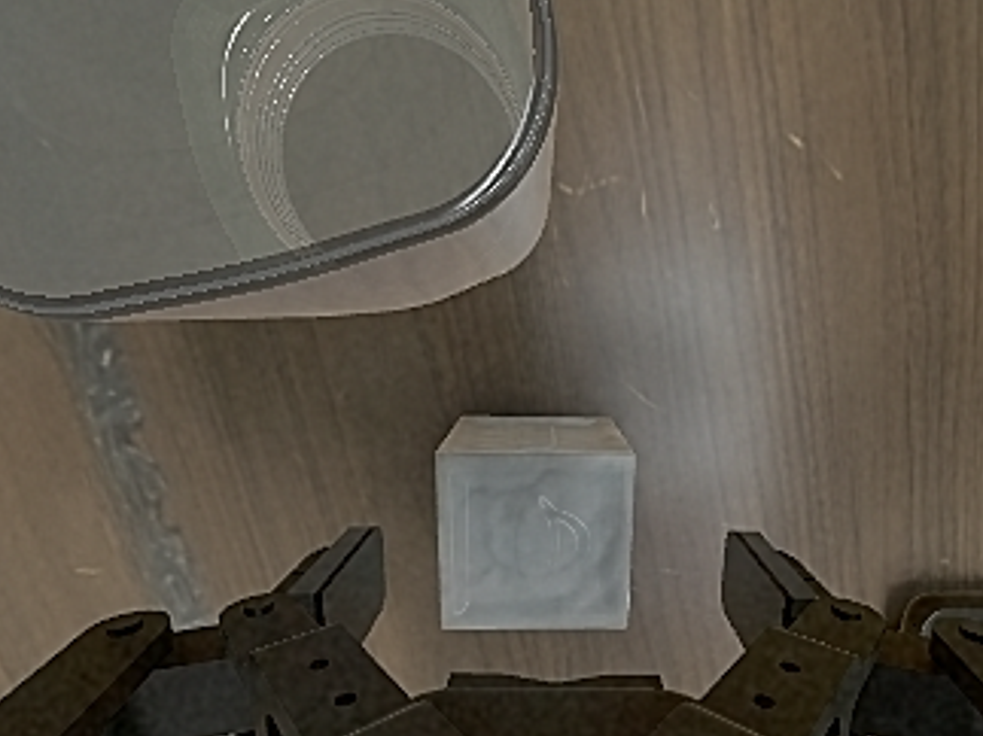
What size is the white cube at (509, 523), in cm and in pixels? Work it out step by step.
Real size ≈ 5.3 cm
Edges: (439, 523), (633, 523)
Apparent size = 633 - 439 = 194 px
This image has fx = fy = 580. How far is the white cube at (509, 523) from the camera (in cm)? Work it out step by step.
Distance from the camera = focal length · real size / apparent size = 580 · 5.3 / 194 = 15.8 cm
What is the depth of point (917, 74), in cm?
18.7
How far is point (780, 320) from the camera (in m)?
0.20
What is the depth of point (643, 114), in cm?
18.6
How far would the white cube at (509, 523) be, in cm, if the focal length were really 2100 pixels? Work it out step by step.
Distance from the camera = focal length · real size / apparent size = 2100 · 5.3 / 194 = 57.4 cm
